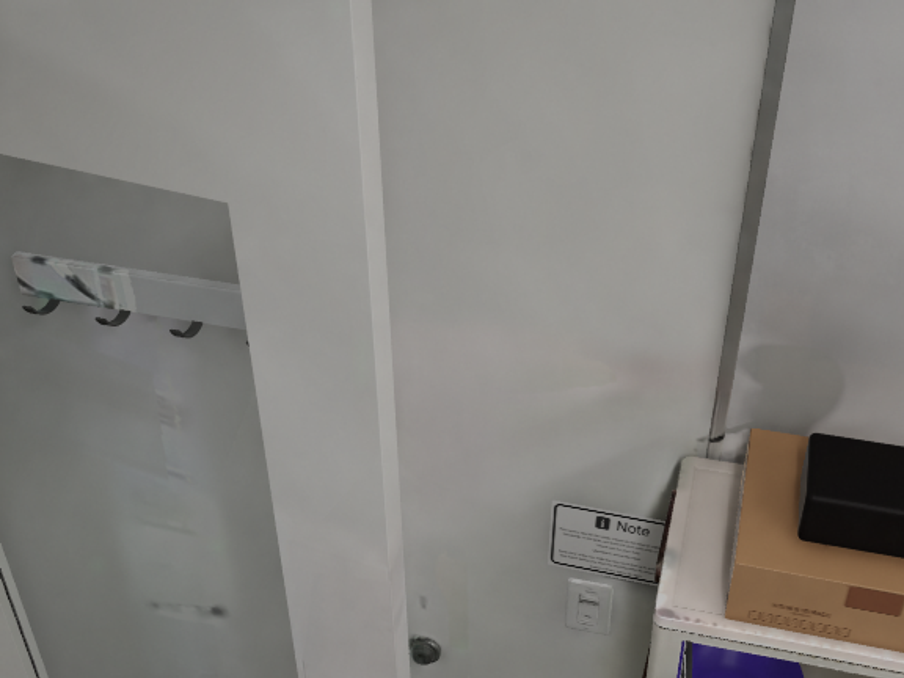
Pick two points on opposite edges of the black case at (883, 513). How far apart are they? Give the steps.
True size ≈ 13.4 cm
Edge pixels: (877, 553), (894, 445)
Size in pixels = √((894 − 877)² + (553 − 445)²) = 109 px
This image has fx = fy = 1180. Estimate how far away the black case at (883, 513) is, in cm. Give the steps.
Depth = focal length × true size ÷ size in pixels = 1180 × 13.4 ÷ 109 = 145.1 cm
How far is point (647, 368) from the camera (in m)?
1.60
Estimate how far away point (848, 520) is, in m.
1.34
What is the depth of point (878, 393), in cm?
152.1
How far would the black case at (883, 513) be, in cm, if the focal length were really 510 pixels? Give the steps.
Depth = focal length × true size ÷ size in pixels = 510 × 13.4 ÷ 109 = 62.7 cm
